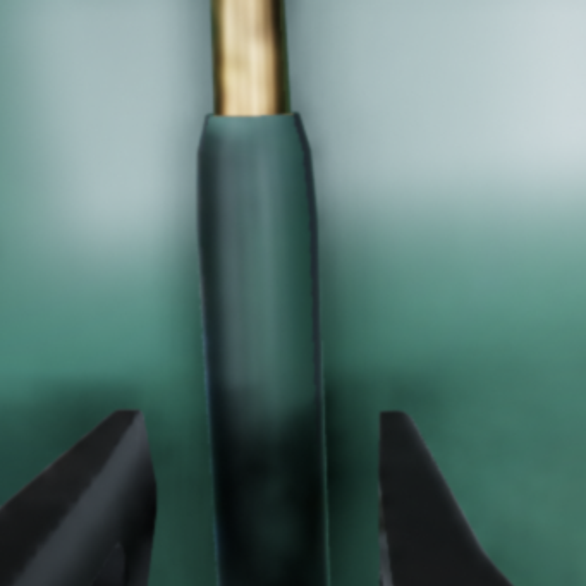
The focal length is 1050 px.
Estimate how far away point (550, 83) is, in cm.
12.4
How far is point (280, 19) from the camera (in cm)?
11.2
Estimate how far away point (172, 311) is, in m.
0.128
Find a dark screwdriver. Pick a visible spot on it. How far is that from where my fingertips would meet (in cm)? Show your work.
Where the fingertips would meet: pixel (265, 450), depth ≈ 11.8 cm
Dark screwdriver: pixel (274, 193), depth ≈ 11.2 cm
Forward = object depth - fingertip depth = 11.2 - 11.8 = -0.6 cm
Right of the fingertips ≈ 0.2 cm
Down from the fingertips ≈ -2.8 cm
Distance = √(forward² + right² + down²) = √((-0.6)² + 0.2² + (-2.8)²) = 2.9 cm
